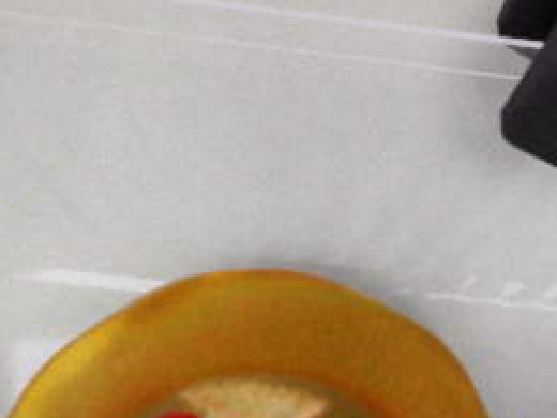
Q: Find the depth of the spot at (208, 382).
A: about 10.9 centimetres
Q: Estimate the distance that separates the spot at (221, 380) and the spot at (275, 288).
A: about 1.4 centimetres
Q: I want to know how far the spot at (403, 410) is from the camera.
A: about 10.6 centimetres
